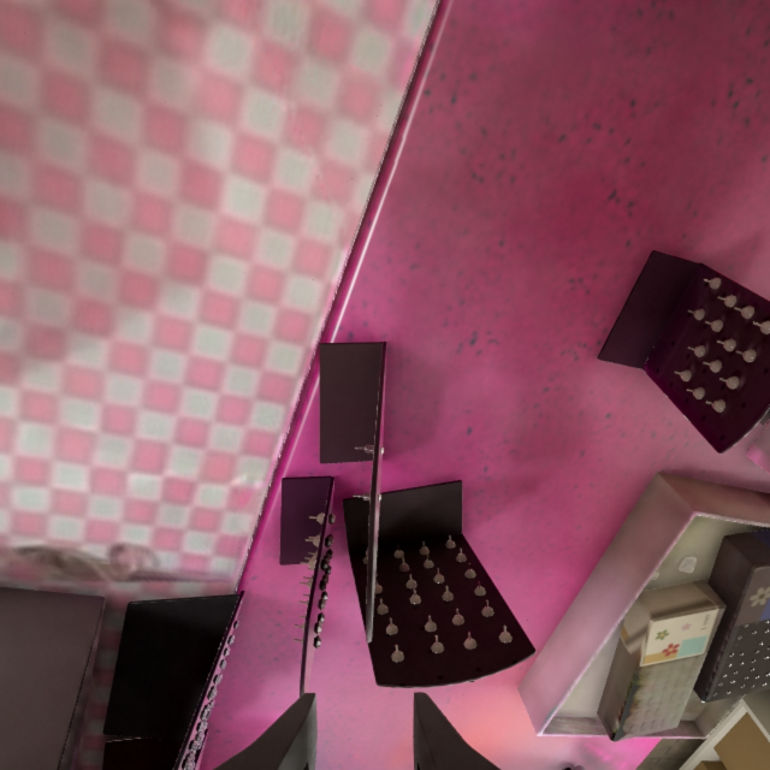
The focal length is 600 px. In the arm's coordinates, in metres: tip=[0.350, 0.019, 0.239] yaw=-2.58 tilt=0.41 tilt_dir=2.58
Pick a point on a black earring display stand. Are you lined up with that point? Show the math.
Black earring display stand: pixel (348, 392)
Going straight down, the gripper lands at: (315, 406)
Gap right in the picture ≈ 0.015 m
Gap up in the picture ≈ 0.007 m
Picture right, in the arm's axes = (cos(yaw), sin(yaw)) = (cos(-2.58), sin(-2.58)) = (-0.846, -0.533)
Picture up, in the arm's axes = (-sin(yaw), cos(yaw)) = (0.533, -0.846)
Move = gap right × picture right + gap up × picture up = 0.015 × (-0.846, -0.533) + 0.007 × (0.533, -0.846) = (-0.009, -0.014) m
Goal = tip + move = (0.350, 0.019) + (-0.009, -0.014) = (0.341, 0.005) m
Length of the move = √((-0.009)² + (-0.014)²) = 0.017 m
Lined up (within 0.02 m)? 0.017 < 0.02, so yes
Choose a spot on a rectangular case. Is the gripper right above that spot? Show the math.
Rectangular case: pixel (673, 631)
Going straight down, the gripper lands at: (315, 406)
Gap right in the picture ≈ 0.184 m
Gap up in the picture ≈ -0.139 m
Picture right, in the arm's axes = (cos(yaw), sin(yaw)) = (cos(-2.58), sin(-2.58)) = (-0.846, -0.533)
Picture up, in the arm's axes = (-sin(yaw), cos(yaw)) = (0.533, -0.846)
Move = gap right × picture right + gap up × picture up = 0.184 × (-0.846, -0.533) + (-0.139) × (0.533, -0.846) = (-0.230, 0.020) m
Goal = tip + move = (0.350, 0.019) + (-0.230, 0.020) = (0.120, 0.039) m
Length of the move = √((-0.230)² + 0.020²) = 0.231 m
Lined up (within 0.02 m)? 0.231 ≥ 0.02, so no
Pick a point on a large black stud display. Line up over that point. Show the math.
Large black stud display: pixel (147, 680)
Going straight down, the gripper lands at: (315, 406)
Gap right in the picture ≈ -0.099 m
Gap up in the picture ≈ -0.160 m
Picture right, in the arm's axes = (cos(yaw), sin(yaw)) = (cos(-2.58), sin(-2.58)) = (-0.846, -0.533)
Picture up, in the arm's axes = (-sin(yaw), cos(yaw)) = (0.533, -0.846)
Move = gap right × picture right + gap up × picture up = -0.099 × (-0.846, -0.533) + (-0.160) × (0.533, -0.846) = (-0.002, 0.188) m
Goal = tip + move = (0.350, 0.019) + (-0.002, 0.188) = (0.348, 0.207) m
Length of the move = √((-0.002)² + 0.188²) = 0.188 m
Lined up already (within 0.02 m)? 0.188 ≥ 0.02, so no
